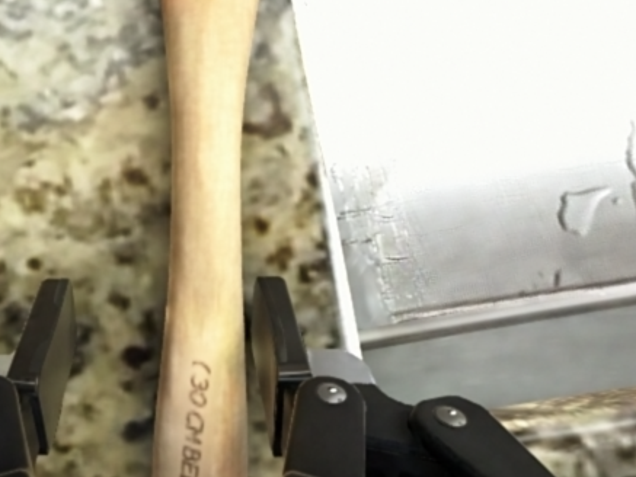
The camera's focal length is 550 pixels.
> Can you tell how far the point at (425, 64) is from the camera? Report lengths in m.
Close to 0.333 m.
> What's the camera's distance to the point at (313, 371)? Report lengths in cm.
Estimated at 11.4 cm.
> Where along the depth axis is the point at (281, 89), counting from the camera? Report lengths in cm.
About 15.2 cm.
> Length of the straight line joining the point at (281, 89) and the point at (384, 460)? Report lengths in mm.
Around 96 mm.
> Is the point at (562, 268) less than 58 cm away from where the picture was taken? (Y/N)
Y.
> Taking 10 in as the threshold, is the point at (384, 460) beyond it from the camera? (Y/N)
N.
